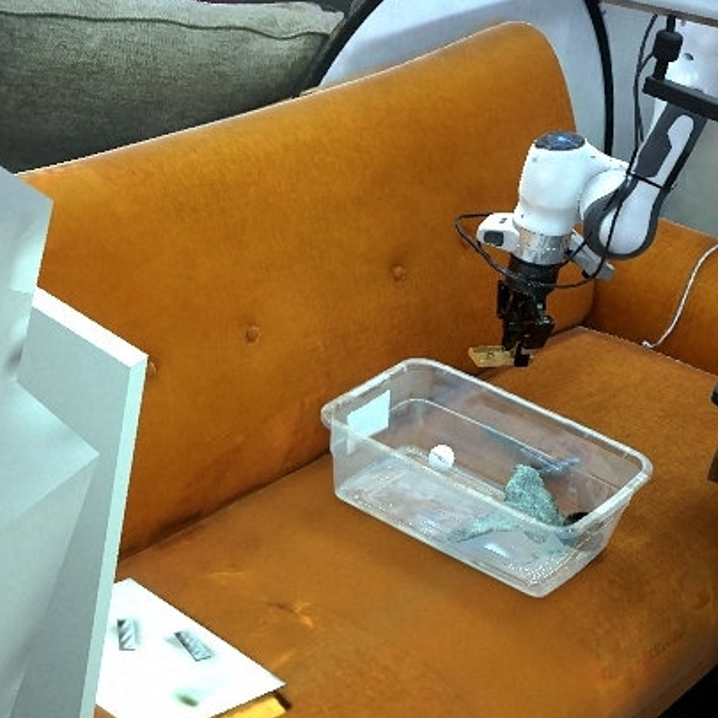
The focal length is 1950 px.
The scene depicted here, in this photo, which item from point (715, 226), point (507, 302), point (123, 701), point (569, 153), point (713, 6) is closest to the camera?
point (713, 6)

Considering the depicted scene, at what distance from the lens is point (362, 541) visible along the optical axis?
2.621m

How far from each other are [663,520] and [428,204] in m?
0.594

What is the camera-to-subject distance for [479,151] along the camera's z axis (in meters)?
3.077

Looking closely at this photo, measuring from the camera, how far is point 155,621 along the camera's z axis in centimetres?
239.1

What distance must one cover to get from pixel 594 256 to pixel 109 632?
933mm

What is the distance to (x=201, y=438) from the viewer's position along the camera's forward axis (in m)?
2.585

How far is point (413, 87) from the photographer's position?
3.003 meters

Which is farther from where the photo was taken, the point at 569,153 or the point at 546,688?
the point at 569,153

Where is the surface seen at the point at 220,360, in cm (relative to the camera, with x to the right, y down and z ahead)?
(-18.4, 0.2, 260.3)

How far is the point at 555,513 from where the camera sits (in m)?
2.706

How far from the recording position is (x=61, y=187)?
2.458 meters

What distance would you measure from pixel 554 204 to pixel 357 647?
720mm

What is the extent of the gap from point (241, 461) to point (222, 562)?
0.184 m

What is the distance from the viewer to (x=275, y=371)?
268.7 centimetres

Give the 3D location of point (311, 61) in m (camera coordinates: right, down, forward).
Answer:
(-0.075, -0.465, 3.057)

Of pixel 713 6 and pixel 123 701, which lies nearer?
pixel 713 6
